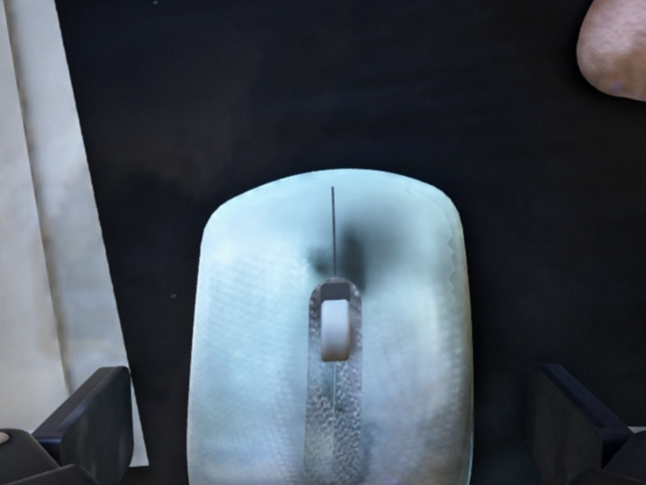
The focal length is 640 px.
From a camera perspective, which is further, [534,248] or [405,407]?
[534,248]

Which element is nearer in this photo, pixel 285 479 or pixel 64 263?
pixel 285 479

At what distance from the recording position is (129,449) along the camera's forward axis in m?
0.136

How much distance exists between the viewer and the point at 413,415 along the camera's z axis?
0.402 feet

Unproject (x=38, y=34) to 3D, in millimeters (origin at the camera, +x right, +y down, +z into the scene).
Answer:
(-62, -45, 139)

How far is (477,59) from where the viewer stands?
0.140m

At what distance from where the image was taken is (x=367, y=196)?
13.1 centimetres

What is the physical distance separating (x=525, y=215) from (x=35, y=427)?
4.94 inches

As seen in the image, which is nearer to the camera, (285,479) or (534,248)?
(285,479)

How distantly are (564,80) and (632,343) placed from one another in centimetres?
6.3

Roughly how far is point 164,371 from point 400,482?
0.206 ft

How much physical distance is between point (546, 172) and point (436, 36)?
0.039 m

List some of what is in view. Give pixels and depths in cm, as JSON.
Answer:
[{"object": "white computer mouse", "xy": [330, 260], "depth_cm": 12.6}]

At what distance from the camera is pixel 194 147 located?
14.5 cm

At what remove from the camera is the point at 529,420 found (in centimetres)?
13.6

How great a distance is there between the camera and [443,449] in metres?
0.125

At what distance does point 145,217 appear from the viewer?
14.8 centimetres

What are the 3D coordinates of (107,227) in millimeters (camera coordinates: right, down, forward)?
(-50, -3, 148)
